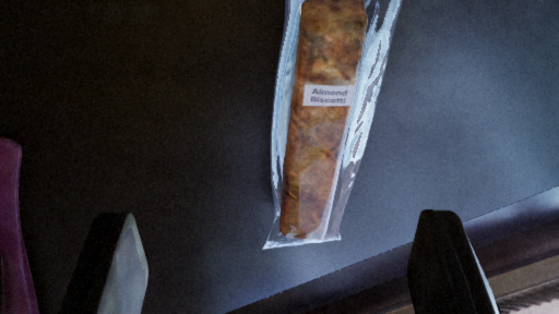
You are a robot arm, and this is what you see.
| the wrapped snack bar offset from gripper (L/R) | Right 20 millimeters |
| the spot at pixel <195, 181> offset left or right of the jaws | Left 43 millimeters |
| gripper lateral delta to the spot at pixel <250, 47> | Left 12 millimeters |
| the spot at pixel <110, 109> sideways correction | Left 76 millimeters |
